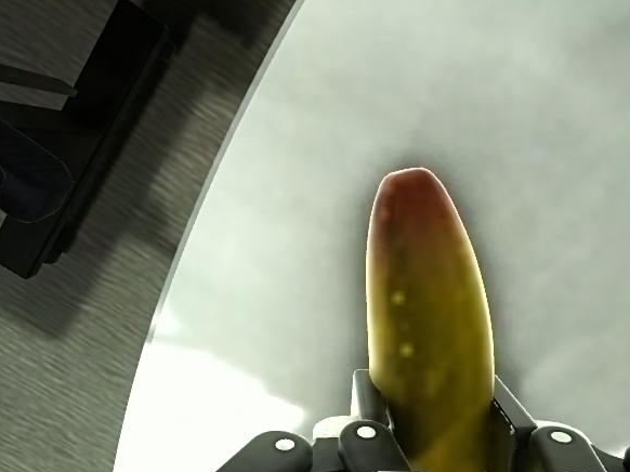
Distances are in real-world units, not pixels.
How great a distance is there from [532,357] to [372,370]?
0.057 meters

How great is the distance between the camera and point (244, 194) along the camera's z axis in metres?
0.163

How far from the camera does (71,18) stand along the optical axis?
86.1cm

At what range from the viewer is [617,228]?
0.165m

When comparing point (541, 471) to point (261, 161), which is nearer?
point (541, 471)

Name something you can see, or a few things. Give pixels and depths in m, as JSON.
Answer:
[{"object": "yellow banana", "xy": [418, 250], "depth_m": 0.136}]

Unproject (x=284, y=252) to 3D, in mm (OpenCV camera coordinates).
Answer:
(-10, 6, 166)

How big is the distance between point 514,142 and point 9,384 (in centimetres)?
104.5

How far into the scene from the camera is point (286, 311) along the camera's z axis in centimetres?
16.9

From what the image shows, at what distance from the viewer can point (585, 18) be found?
0.157 m

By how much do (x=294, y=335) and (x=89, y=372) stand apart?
35.53 inches

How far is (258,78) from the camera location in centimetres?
15.9

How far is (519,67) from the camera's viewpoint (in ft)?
0.521

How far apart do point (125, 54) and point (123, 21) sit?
4.1 cm

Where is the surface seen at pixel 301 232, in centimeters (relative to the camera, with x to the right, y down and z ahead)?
(-0.4, 0.0, 16.5)

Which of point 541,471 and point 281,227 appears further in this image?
point 281,227

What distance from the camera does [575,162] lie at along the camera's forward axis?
163mm
